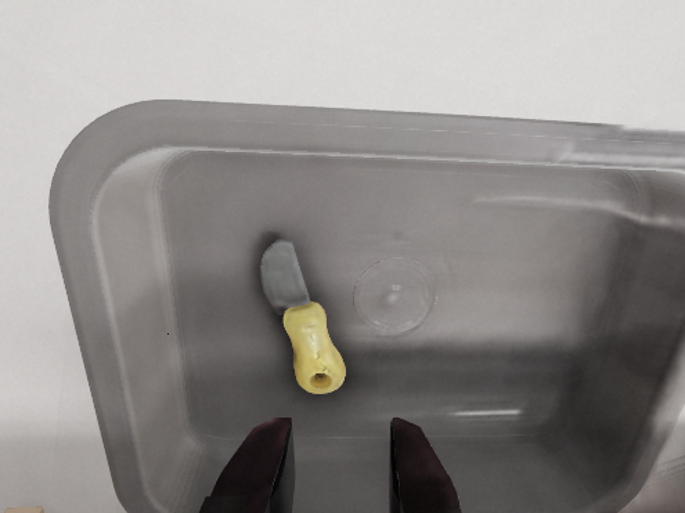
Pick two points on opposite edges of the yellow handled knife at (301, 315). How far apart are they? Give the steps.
Real size ~ 1.8 cm
Opposite edges: (283, 323), (323, 308)
Size in the image = sqrt((323 - 283)**2 + (323 - 308)**2) = 43 px
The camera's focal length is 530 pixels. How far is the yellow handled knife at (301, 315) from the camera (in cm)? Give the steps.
Distance from the camera = focal length * real size / size in the image = 530 * 1.8 / 43 = 22.2 cm
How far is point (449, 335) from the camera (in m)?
0.243
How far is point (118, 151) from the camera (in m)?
0.147
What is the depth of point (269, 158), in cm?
19.5
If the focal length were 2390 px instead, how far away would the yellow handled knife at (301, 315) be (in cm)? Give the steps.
Distance from the camera = focal length * real size / size in the image = 2390 * 1.8 / 43 = 100.0 cm
